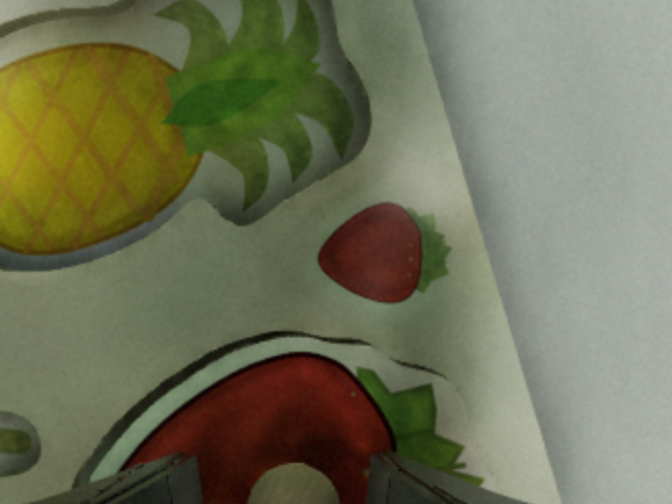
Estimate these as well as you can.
[INFO] the spot at (566,91) camera range: 0.101m
[INFO] the spot at (551,70) camera depth: 0.101m
[INFO] camera-to-spot at (266,307) distance: 0.091m
[INFO] the spot at (338,276) depth from viewpoint: 0.091m
[INFO] the spot at (44,486) depth value: 0.090m
[INFO] sensor-to-spot at (463,262) distance: 0.092m
[INFO] the spot at (368,108) depth value: 0.093m
[INFO] point-to-point distance the spot at (44,486)–the spot at (368,108): 0.077m
